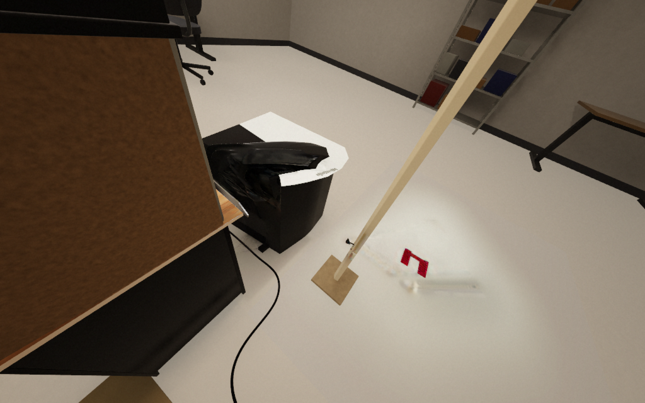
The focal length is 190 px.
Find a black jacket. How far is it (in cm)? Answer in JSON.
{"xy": [237, 171], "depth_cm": 69.0}
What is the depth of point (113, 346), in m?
0.41
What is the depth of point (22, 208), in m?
0.20
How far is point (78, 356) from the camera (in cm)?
34.9
